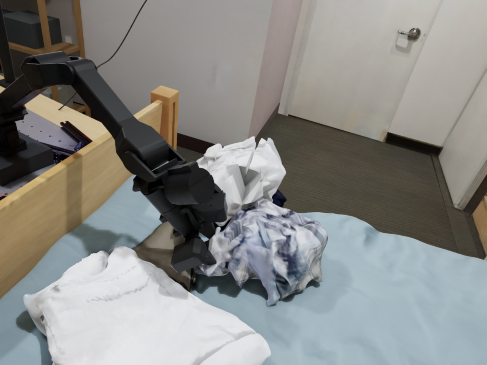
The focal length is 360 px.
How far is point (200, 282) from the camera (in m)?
0.748
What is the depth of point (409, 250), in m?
0.924
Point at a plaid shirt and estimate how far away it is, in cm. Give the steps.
Pixel: (257, 233)
Endpoints: (216, 228), (322, 277)
Apparent span = sqrt((322 - 216)^2 + (277 - 228)^2) = 117 px
Physical span ≈ 25.3 cm
Distance from the camera = focal length * physical span / apparent span = 360 * 25.3 / 117 = 77.8 cm
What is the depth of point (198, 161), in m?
0.977
